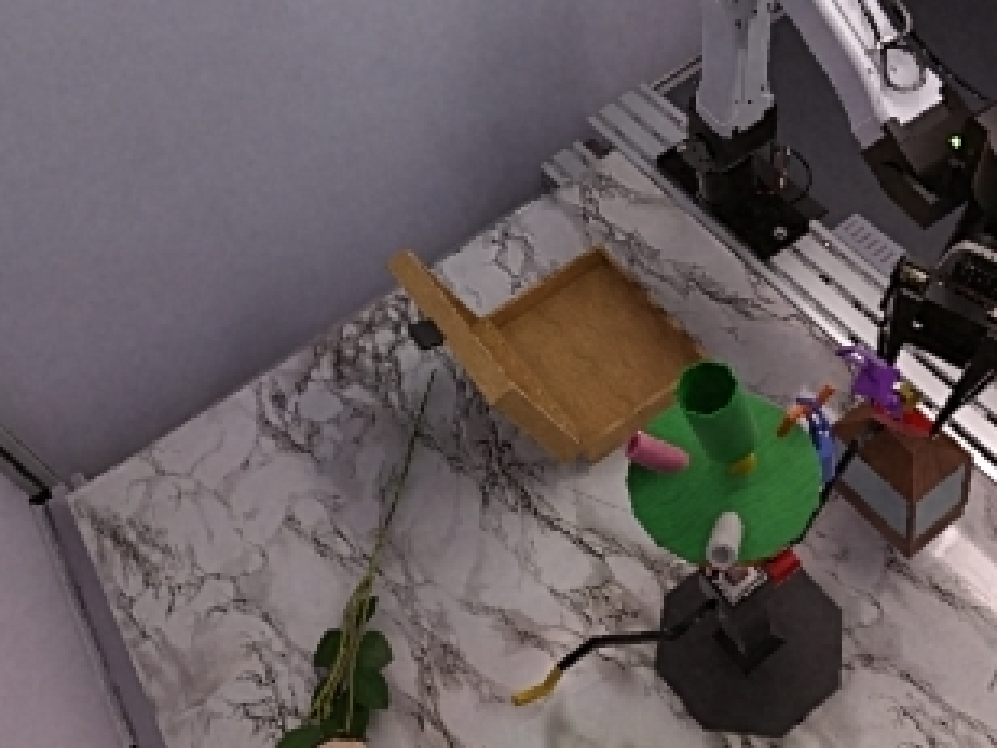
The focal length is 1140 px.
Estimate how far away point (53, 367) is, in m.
1.162
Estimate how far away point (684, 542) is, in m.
0.696
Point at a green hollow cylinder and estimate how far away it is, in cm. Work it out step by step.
Location: (700, 396)
Edge pixels: (689, 426), (746, 398)
Apparent size = √((746 - 689)² + (426 - 398)²) = 64 px
Physical size ≈ 3.6 cm
Depth = focal length · physical size / apparent size = 1140 · 3.6 / 64 = 64.1 cm
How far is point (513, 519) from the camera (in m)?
1.059
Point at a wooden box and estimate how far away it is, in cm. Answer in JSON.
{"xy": [600, 377], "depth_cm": 113.2}
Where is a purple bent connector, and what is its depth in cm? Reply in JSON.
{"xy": [882, 374], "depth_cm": 71.0}
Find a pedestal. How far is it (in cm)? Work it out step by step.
Location: (762, 701)
Edge pixels: (686, 710), (841, 615)
Apparent size = √((841 - 686)² + (710 - 615)²) = 182 px
Physical size ≈ 14.8 cm
Depth = focal length · physical size / apparent size = 1140 · 14.8 / 182 = 92.7 cm
